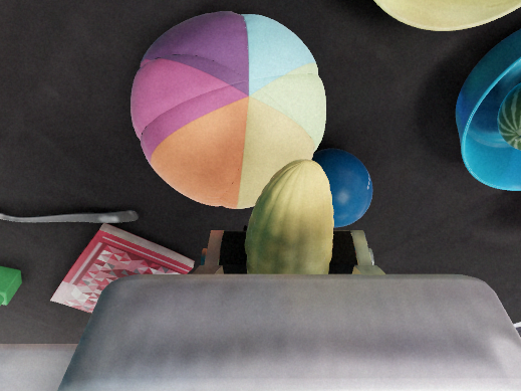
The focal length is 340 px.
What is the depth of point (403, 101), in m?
0.252
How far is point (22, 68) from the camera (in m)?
0.237
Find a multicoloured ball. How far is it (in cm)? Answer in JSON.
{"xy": [263, 119], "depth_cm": 15.1}
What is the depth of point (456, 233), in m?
0.353
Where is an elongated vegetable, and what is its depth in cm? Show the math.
Location: (301, 242)
Opposite edges: (250, 216), (333, 216)
Span in the image = 333 - 250 = 83 px
True span ≈ 2.6 cm
Distance = focal length * true span / span in the image = 340 * 2.6 / 83 = 10.7 cm
